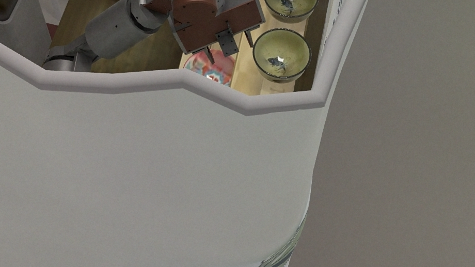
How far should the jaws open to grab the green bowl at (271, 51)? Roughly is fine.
About 11 cm, judging by the image.
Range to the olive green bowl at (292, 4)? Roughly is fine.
The olive green bowl at (292, 4) sits about 165 cm away.
